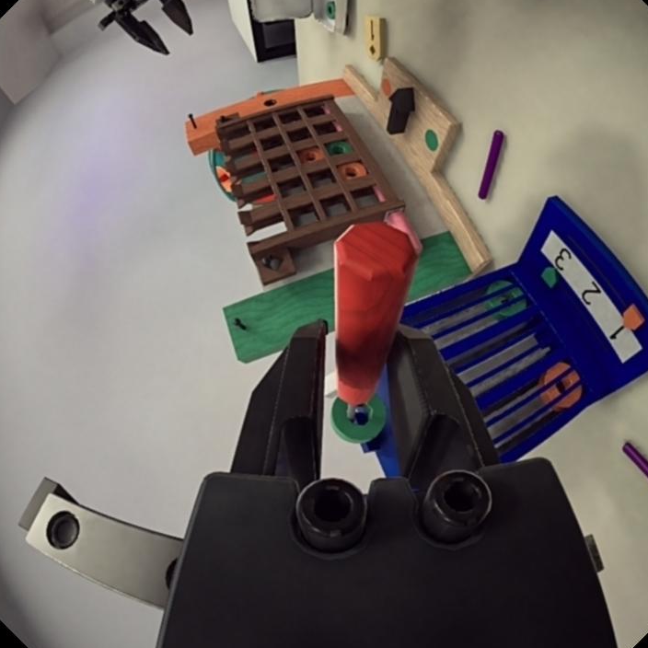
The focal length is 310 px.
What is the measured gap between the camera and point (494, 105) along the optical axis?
16.2cm

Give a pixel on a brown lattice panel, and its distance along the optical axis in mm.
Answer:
[285,181], 280 mm

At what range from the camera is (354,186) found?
0.876ft

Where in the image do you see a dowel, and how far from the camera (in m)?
(641,461), 0.115 m

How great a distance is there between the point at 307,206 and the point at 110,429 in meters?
0.82

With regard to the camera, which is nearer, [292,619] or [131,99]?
[292,619]

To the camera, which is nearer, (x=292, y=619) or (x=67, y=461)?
(x=292, y=619)

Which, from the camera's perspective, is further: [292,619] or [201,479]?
[201,479]

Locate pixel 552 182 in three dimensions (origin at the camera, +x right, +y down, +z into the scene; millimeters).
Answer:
(152, -94, 150)

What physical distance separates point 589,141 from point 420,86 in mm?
174

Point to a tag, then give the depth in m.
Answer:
[374,33], 0.228 m

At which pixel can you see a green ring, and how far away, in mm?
(351, 433), 152 mm

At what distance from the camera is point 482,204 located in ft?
0.77

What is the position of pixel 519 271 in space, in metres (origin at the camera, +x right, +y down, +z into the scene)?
(0.139, -0.037, 0.187)

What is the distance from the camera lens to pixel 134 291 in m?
0.78

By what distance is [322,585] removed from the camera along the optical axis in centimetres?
1.7

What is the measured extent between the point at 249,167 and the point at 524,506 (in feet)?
1.07

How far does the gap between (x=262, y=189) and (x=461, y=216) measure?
0.636 ft

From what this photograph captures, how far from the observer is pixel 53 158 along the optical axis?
952mm

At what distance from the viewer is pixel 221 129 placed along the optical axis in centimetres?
28.9

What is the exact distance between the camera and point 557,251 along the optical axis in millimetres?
159
